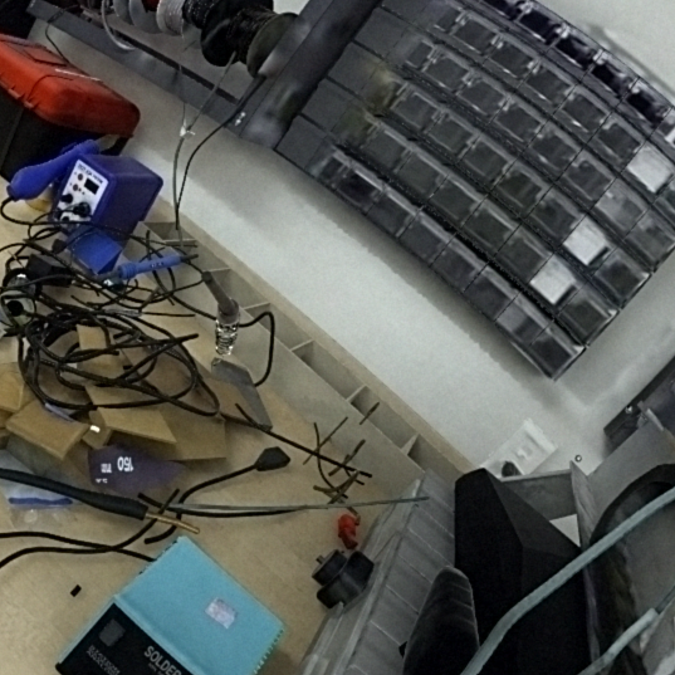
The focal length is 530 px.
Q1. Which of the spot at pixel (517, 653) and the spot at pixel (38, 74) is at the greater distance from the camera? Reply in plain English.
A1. The spot at pixel (38, 74) is more distant.

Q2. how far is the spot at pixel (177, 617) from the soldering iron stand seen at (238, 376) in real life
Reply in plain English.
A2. Around 470 millimetres.

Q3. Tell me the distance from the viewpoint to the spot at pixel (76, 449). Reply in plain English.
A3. Around 482 millimetres.

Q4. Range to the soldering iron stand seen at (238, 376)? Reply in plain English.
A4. Its depth is about 766 millimetres.

